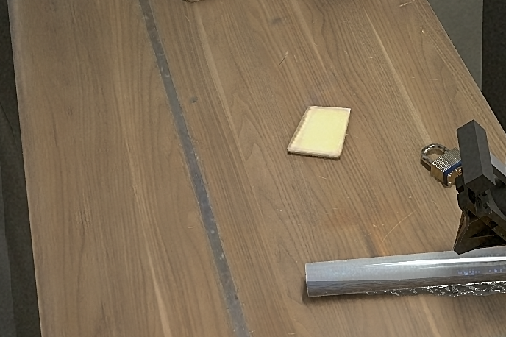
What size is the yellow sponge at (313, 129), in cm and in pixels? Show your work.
Actual span ≈ 7.8 cm
Endpoints: (297, 127), (345, 134)
Span in the image = √((345 − 297)² + (134 − 127)²) = 49 px
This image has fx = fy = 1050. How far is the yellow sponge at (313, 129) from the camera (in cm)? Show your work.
Depth = focal length × actual span ÷ span in the image = 1050 × 7.8 ÷ 49 = 167.1 cm
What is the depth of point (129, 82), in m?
1.822
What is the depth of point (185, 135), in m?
1.707
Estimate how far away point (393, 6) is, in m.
1.849
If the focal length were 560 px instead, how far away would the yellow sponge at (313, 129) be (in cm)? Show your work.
Depth = focal length × actual span ÷ span in the image = 560 × 7.8 ÷ 49 = 89.1 cm
